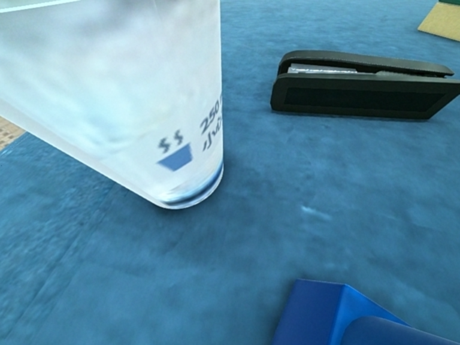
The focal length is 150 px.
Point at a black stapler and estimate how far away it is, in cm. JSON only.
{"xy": [366, 93], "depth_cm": 10.7}
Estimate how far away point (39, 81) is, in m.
0.024
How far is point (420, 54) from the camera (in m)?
0.172
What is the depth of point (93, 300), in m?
0.068
